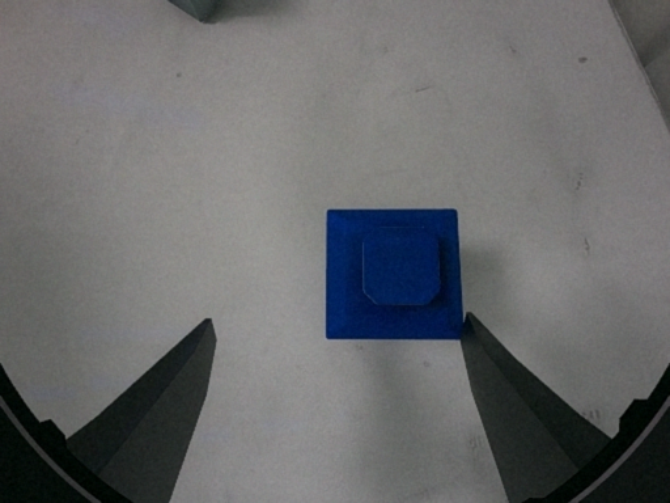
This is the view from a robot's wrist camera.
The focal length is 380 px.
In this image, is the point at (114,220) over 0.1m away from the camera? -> Yes.
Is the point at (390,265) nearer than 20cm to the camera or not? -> Yes.
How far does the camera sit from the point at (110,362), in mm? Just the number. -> 194
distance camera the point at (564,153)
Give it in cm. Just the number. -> 21
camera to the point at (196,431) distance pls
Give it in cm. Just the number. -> 19
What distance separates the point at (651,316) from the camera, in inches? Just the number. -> 8
